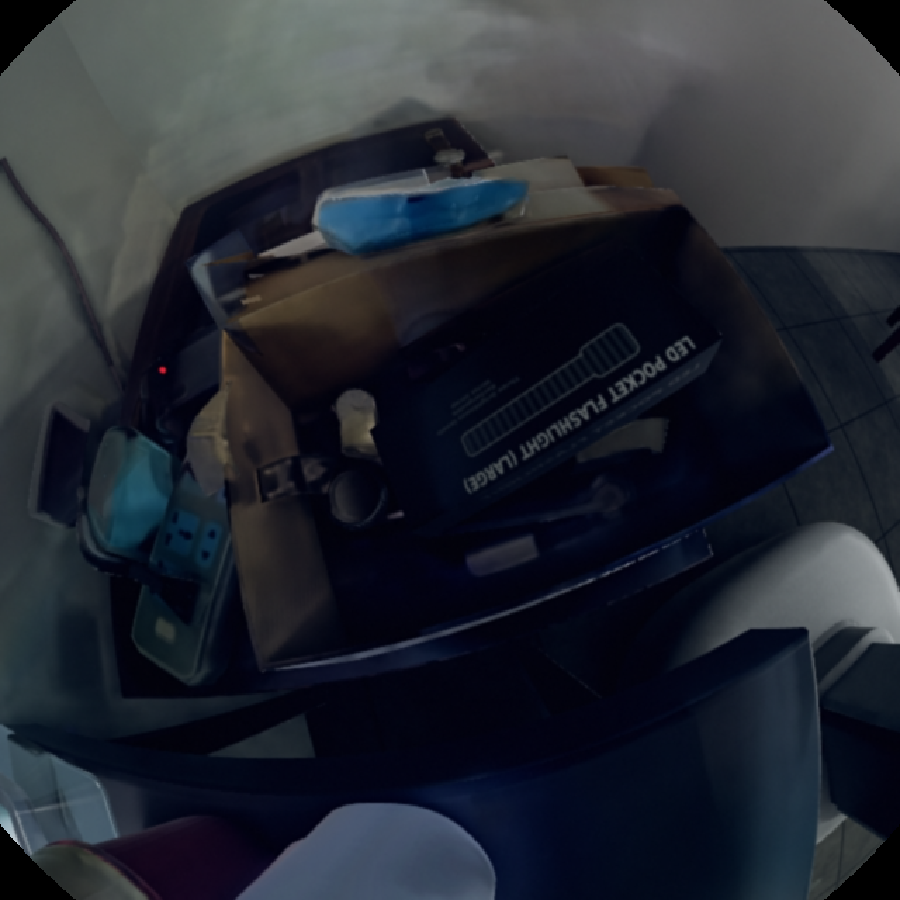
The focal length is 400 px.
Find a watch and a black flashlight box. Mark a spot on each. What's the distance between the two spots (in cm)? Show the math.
Watch: at (345, 504), depth ≈ 27.6 cm
Black flashlight box: at (595, 336), depth ≈ 19.8 cm
Difference in the image plane ≈ 18.0 cm
Depth difference = 27.6 − 19.8 = 7.8 cm
Straight-line distance = √(difference in the image plane² + depth difference²) = √(18.0² + 7.8²) = 19.6 cm
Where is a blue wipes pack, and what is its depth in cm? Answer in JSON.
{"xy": [346, 234], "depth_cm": 23.4}
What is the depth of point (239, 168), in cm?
52.9
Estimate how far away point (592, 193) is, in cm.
24.4
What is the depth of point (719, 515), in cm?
14.9
